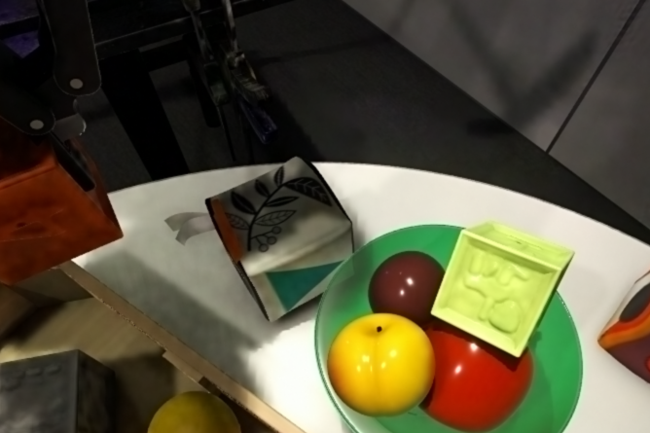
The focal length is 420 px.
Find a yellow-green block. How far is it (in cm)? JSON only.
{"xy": [509, 287], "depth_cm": 22.4}
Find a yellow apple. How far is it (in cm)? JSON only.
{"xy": [382, 354], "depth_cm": 22.1}
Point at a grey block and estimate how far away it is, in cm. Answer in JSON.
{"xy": [64, 384], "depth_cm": 25.1}
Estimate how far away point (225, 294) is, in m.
0.342
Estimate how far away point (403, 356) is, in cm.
21.9
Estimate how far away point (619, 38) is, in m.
1.050
